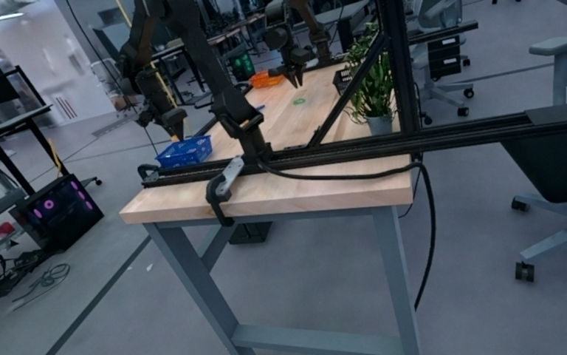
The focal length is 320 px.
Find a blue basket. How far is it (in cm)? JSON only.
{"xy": [163, 160], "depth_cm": 101.9}
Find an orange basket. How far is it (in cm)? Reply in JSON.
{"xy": [255, 80], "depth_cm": 154.5}
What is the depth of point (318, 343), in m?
1.031
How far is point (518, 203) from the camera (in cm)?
149.2
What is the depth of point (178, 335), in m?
1.549
